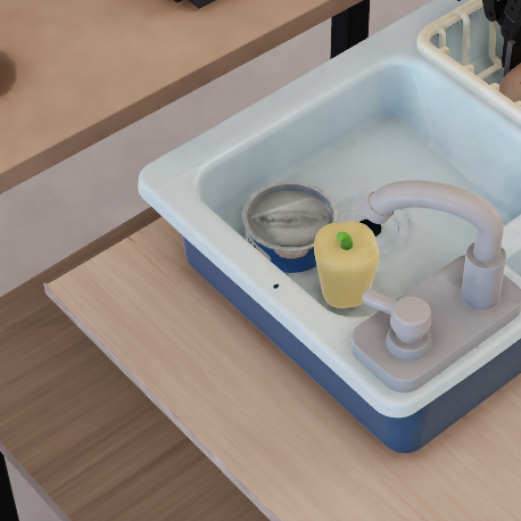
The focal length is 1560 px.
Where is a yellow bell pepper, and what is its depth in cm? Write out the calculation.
Position in the image: (355, 273)
Opposite edges: (342, 222), (353, 307)
Size in pixels = √((353 − 342)² + (307 − 222)²) = 86 px
Physical size ≈ 5.8 cm
Depth = focal length × physical size / size in pixels = 1560 × 5.8 / 86 = 105.2 cm
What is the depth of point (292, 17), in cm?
131.4
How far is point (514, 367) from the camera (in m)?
1.029
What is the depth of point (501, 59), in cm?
121.8
